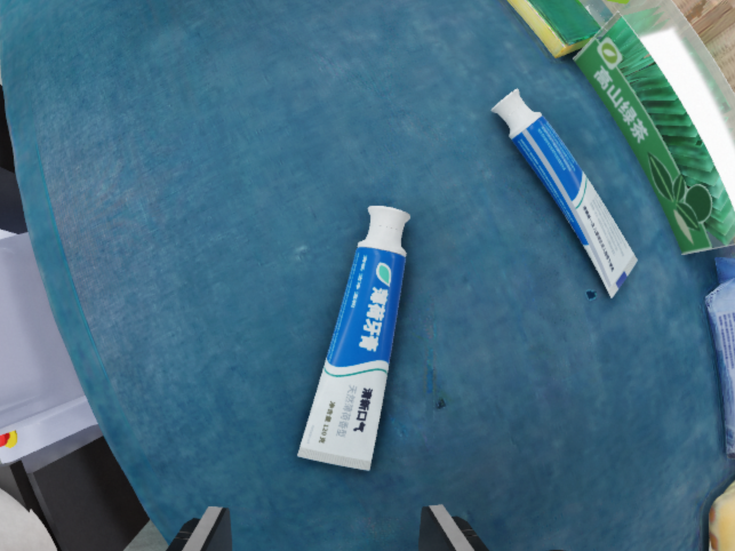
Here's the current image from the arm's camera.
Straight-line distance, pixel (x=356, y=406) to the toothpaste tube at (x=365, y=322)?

0.064m

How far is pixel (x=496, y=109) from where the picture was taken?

0.326m

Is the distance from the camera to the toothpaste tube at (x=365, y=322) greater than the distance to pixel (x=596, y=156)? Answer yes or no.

No

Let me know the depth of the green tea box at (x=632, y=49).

0.292m

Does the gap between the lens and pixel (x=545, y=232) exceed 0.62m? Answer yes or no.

No

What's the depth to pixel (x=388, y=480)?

0.309m

